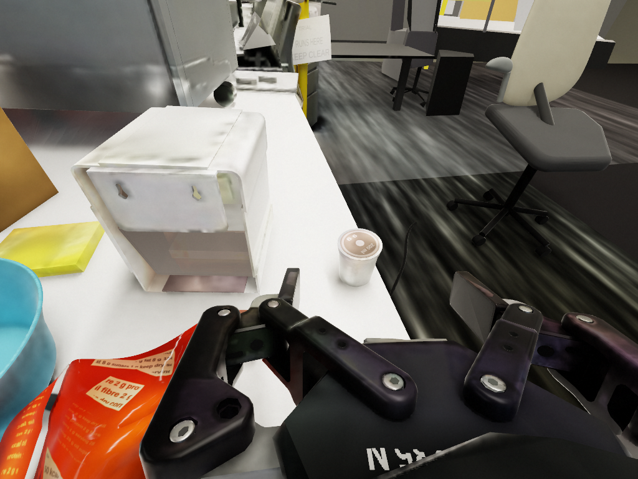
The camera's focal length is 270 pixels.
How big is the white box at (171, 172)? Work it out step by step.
Physical size ≈ 18.0 cm
Edge pixels: (170, 291), (173, 106)
Size in the image = √((173 − 170)² + (291 − 106)²) = 185 px
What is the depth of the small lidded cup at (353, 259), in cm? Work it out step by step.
Physical size ≈ 6.1 cm
Edge pixels: (345, 283), (365, 229)
Size in the image = √((365 − 345)² + (283 − 229)²) = 58 px
Depth = focal length × physical size / size in the image = 270 × 6.1 / 58 = 28.4 cm
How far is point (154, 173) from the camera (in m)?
0.182
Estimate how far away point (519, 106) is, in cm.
148.3
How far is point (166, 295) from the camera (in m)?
0.275
